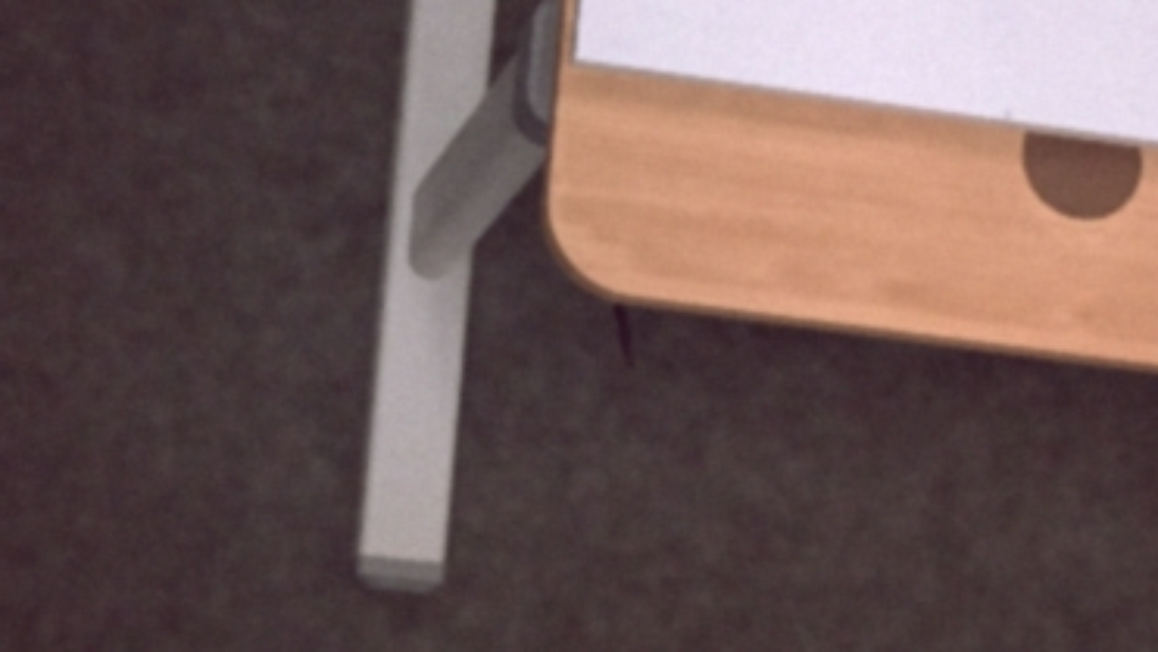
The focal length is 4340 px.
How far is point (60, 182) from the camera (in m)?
2.514
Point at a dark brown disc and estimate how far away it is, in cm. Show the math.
Location: (1103, 179)
Edge pixels: (1024, 170), (1137, 187)
Span in pixels = √((1137 − 1024)² + (187 − 170)²) = 114 px
Actual span ≈ 5.5 cm
Depth = focal length × actual span / span in pixels = 4340 × 5.5 / 114 = 209.4 cm
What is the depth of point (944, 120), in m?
2.009
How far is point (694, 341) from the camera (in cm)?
260.6
